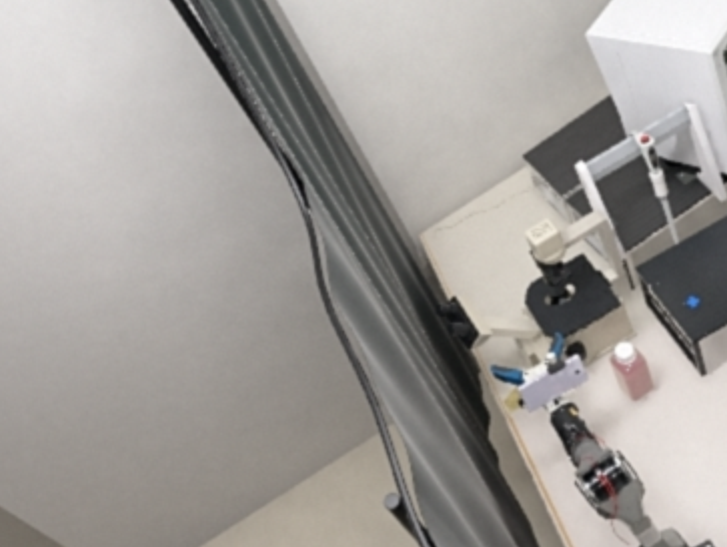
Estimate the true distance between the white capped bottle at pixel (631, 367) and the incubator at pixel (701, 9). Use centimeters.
78

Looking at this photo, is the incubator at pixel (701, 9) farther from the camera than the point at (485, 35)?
Nope.

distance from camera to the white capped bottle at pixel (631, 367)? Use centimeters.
222

